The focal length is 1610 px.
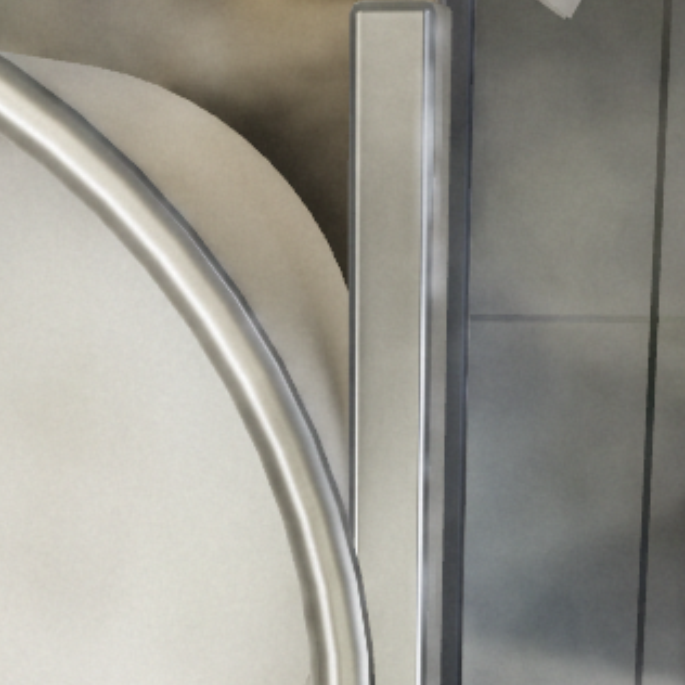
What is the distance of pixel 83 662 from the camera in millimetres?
179

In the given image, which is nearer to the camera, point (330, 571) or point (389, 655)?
point (330, 571)

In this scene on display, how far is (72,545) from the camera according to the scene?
176mm

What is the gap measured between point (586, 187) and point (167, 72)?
2.457ft

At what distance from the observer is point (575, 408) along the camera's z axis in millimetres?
993

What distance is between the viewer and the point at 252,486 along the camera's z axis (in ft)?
0.57

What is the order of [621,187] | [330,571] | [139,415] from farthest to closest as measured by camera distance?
1. [621,187]
2. [139,415]
3. [330,571]

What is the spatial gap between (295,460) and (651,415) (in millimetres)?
890

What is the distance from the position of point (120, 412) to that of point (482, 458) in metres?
0.84

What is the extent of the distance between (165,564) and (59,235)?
0.04 metres

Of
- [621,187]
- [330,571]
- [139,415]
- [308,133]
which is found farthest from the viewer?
[621,187]

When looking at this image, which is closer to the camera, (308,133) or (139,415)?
(139,415)

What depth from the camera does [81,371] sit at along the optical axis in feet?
0.57

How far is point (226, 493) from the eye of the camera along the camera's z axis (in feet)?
0.57

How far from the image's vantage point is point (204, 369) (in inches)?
6.78

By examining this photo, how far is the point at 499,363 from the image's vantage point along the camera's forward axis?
0.99 meters

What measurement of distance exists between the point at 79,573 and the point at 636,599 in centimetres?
87.4

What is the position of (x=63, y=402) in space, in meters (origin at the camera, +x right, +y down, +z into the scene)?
(-0.030, 0.006, 0.173)

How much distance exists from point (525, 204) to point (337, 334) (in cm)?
78.4

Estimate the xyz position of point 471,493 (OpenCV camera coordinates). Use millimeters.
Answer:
(81, 94, 1010)

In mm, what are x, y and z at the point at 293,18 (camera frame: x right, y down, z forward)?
(-7, -47, 237)

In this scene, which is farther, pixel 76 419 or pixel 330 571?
pixel 76 419

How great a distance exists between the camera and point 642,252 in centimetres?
97.2
